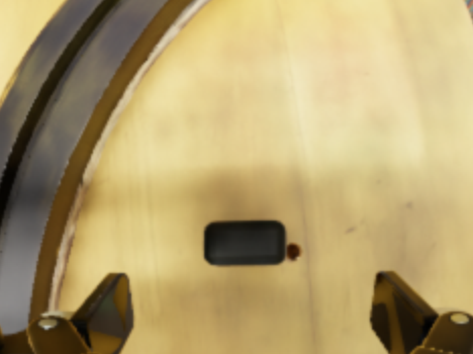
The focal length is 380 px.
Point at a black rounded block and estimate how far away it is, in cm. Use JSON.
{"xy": [229, 245], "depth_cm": 12.4}
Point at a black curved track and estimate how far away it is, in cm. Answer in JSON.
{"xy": [45, 199], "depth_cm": 16.9}
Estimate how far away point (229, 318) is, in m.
0.18
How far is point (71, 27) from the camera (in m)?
0.19
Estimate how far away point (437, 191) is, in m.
0.20
